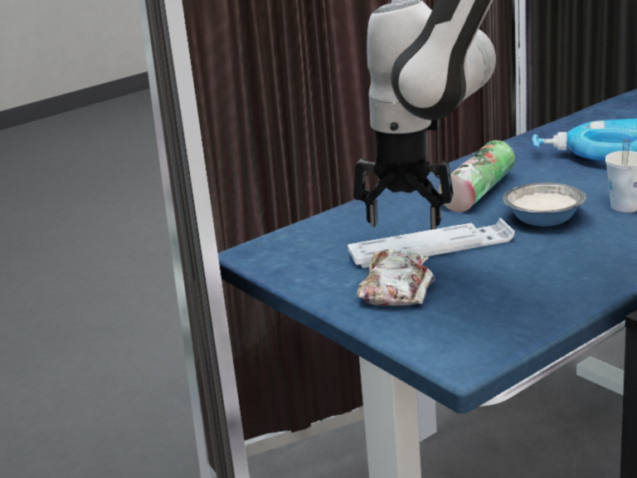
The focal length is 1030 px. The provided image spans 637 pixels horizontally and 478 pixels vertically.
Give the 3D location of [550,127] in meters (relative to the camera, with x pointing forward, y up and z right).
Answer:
(2.163, 0.234, 0.487)

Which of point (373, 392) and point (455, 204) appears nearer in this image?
point (373, 392)

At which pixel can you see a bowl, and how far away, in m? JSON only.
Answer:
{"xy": [534, 217], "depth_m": 1.692}

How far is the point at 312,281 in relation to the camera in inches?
63.10

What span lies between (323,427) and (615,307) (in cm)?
99.1

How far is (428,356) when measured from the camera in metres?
1.370

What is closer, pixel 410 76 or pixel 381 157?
pixel 410 76

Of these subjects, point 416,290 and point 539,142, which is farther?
point 539,142

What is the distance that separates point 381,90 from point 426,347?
1.195 feet

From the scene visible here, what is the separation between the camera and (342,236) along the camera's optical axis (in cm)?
174.7

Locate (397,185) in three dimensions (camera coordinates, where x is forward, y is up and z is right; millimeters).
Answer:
(1531, 80, 118)

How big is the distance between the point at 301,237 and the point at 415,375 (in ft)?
1.552

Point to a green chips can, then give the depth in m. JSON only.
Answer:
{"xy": [479, 174], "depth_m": 1.800}

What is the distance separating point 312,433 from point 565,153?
32.52 inches

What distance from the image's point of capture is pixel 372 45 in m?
1.431

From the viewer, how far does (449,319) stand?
1.457 meters

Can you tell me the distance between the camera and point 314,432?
2.292 meters

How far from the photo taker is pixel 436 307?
1.491 m

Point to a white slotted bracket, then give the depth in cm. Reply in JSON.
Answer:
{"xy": [469, 237], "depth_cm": 165.6}

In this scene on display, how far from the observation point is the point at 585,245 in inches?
64.37
